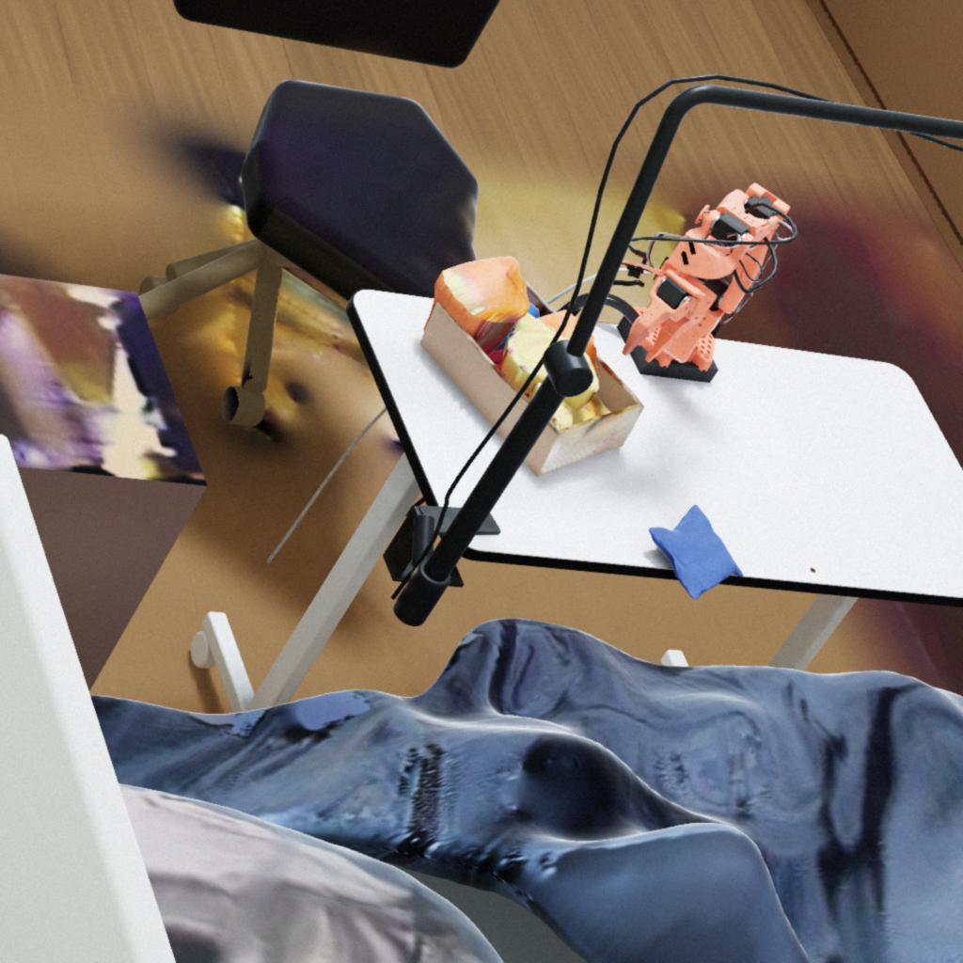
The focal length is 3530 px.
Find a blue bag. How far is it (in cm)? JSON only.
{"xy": [694, 572], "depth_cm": 379.6}
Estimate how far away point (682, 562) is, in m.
3.80
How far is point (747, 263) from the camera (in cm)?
395.6
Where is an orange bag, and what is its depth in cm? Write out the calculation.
Location: (493, 292)
Opposite edges: (436, 281), (523, 315)
Size in the image = sqrt((523 - 436)^2 + (315 - 281)^2) = 93 px
True size ≈ 10.4 cm
Depth = focal length * true size / size in the image = 3530 * 10.4 / 93 = 394.8 cm
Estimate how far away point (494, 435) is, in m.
3.84
